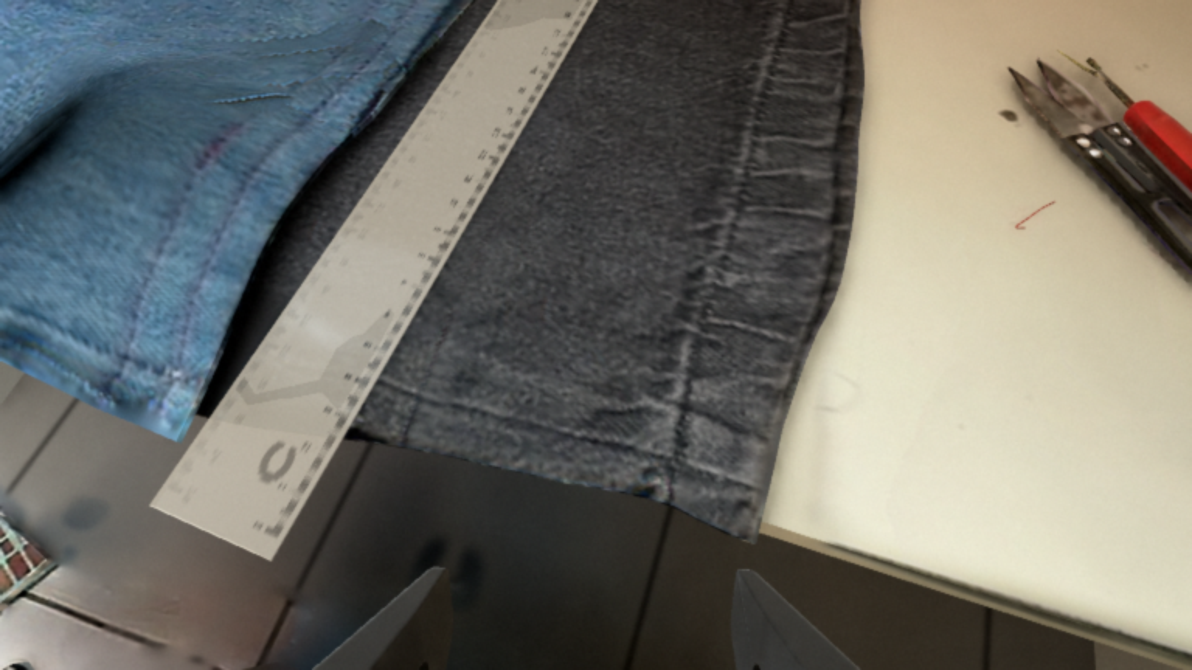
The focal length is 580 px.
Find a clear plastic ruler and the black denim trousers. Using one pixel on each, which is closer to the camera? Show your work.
Clear plastic ruler: at (367, 301), depth ≈ 16.0 cm
Black denim trousers: at (668, 165), depth ≈ 18.5 cm
Compare the depths: 16.0 < 18.5
Answer: clear plastic ruler
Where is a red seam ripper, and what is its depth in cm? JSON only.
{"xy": [1171, 148], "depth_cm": 18.8}
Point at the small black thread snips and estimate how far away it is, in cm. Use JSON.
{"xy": [1063, 117], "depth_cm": 19.9}
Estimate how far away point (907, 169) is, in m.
0.19
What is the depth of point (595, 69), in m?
0.20
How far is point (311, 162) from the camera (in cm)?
17.3
